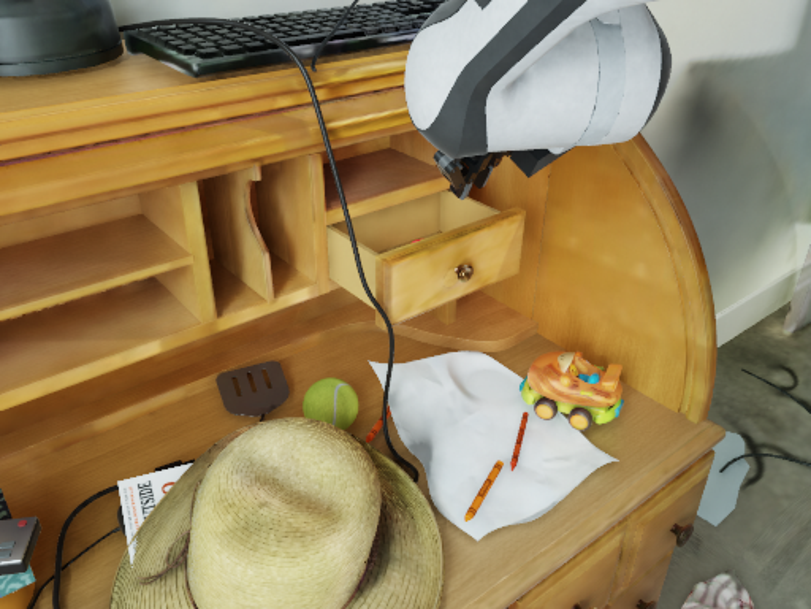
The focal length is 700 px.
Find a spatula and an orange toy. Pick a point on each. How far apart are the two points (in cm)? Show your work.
Spatula: at (238, 405), depth ≈ 86.7 cm
Orange toy: at (590, 384), depth ≈ 83.7 cm
Offset across the image ≈ 43.2 cm
Depth offset = 86.7 - 83.7 = 3.0 cm
Total distance = sqrt(offset across the image^2 + depth offset^2) = sqrt(43.2^2 + 3.0^2) = 43.3 cm
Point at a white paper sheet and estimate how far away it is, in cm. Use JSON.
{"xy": [447, 424], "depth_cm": 83.9}
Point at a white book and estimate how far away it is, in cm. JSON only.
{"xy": [143, 501], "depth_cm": 67.6}
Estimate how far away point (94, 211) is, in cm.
76.0
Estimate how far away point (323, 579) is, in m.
0.560
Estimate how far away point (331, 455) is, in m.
0.626
